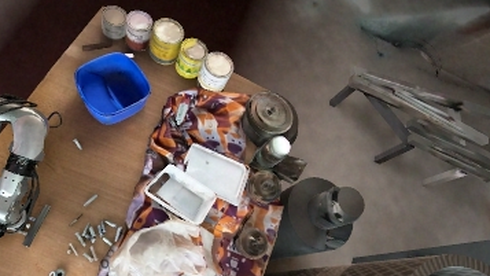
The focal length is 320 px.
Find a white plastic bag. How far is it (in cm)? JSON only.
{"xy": [181, 250], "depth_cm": 94.1}
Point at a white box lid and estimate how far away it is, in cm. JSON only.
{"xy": [217, 166], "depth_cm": 109.4}
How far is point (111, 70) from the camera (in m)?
1.106
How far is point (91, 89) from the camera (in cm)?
108.0
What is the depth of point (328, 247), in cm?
125.7
